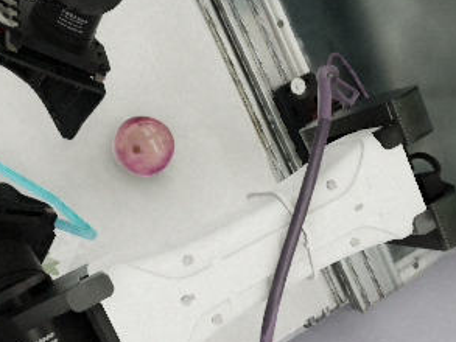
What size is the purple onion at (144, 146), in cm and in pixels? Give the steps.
Real size ~ 8.2 cm
Edge pixels: (121, 123), (165, 167)
Apparent size = sqrt((165 - 121)**2 + (167 - 123)**2) = 62 px
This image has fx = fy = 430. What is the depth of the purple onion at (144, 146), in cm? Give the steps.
Depth = focal length * real size / apparent size = 430 * 8.2 / 62 = 56.9 cm
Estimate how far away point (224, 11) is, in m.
0.65
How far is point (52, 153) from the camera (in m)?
0.59
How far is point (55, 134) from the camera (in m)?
0.59
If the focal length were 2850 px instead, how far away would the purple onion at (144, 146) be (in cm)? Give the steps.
Depth = focal length * real size / apparent size = 2850 * 8.2 / 62 = 376.9 cm
